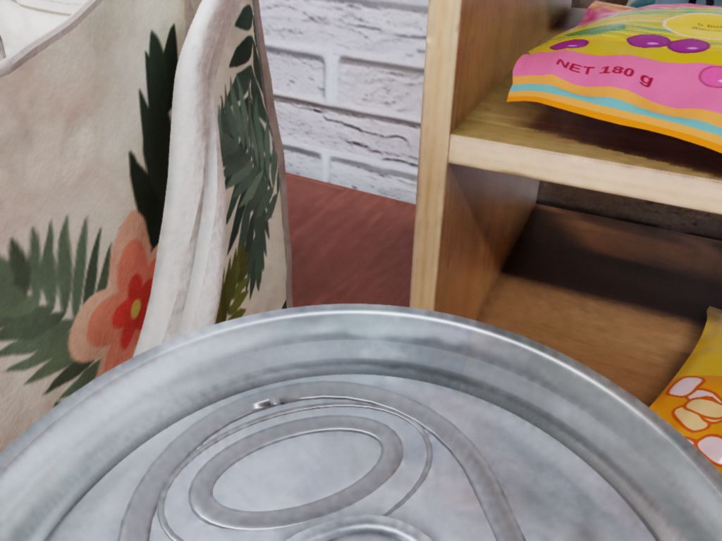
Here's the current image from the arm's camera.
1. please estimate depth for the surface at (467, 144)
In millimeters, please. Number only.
240
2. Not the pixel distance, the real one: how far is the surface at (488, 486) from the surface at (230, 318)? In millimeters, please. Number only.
171
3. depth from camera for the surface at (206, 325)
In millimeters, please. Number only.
128
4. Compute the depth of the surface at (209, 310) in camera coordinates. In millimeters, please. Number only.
129
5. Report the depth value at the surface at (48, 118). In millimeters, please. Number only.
97
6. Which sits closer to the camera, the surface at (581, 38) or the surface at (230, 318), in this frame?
surface at (230, 318)
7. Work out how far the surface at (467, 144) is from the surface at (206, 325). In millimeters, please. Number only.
144
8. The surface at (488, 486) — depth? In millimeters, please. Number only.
49
